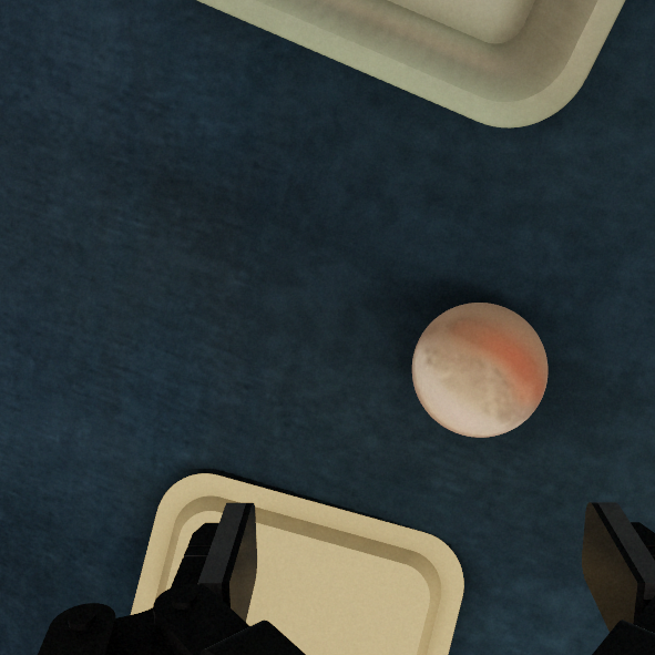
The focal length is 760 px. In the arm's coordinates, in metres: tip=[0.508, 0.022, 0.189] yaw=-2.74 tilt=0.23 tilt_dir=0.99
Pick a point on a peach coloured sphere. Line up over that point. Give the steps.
Peach coloured sphere: pixel (471, 379)
Where the gripper would land: (468, 280)
Error right in the image ≈ 0.006 m
Error up in the image ≈ -0.023 m
Image right, in the arm's axes = (cos(yaw), sin(yaw)) = (cos(-2.74), sin(-2.74)) = (-0.920, -0.391)
Image up, in the arm's axes = (-sin(yaw), cos(yaw)) = (0.391, -0.920)
Move = error right · image right + error up · image up = 0.006 · (-0.920, -0.391) + (-0.023) · (0.391, -0.920) = (-0.015, 0.019) m
Goal = tip + move = (0.508, 0.022) + (-0.015, 0.019) = (0.493, 0.041) m
Distance to move = √((-0.015)² + 0.019²) = 0.024 m
Lined up to begin with (within 0.02 m)? 0.024 ≥ 0.02, so no
